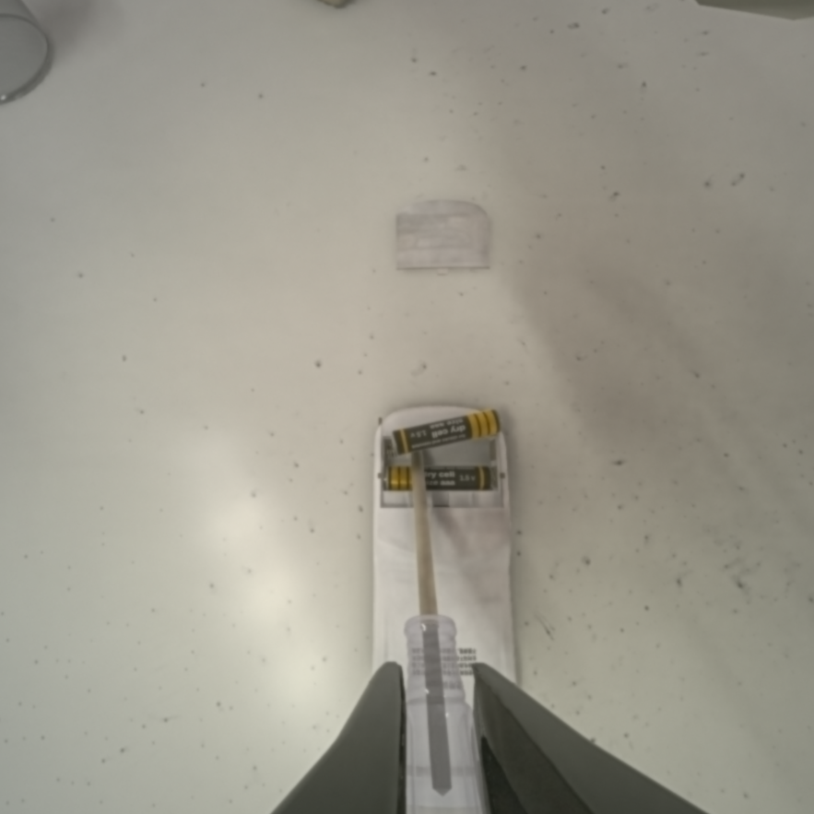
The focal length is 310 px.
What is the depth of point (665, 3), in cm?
18.3
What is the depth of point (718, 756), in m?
0.120
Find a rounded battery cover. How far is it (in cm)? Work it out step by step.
Position in the image: (431, 246)
Endpoints: (396, 238), (488, 236)
Span in pixels = √((488 − 396)² + (238 − 236)²) = 92 px
True span ≈ 4.7 cm
Depth = focal length × true span ÷ span in pixels = 310 × 4.7 ÷ 92 = 15.8 cm
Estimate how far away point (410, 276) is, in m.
0.155
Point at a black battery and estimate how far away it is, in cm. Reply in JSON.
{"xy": [442, 482], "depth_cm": 12.1}
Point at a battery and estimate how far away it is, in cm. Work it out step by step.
Position in the image: (470, 426)
Endpoints: (392, 443), (500, 420)
Span in pixels = √((500 − 392)² + (443 − 420)²) = 110 px
True span ≈ 4.2 cm
Depth = focal length × true span ÷ span in pixels = 310 × 4.2 ÷ 110 = 11.8 cm
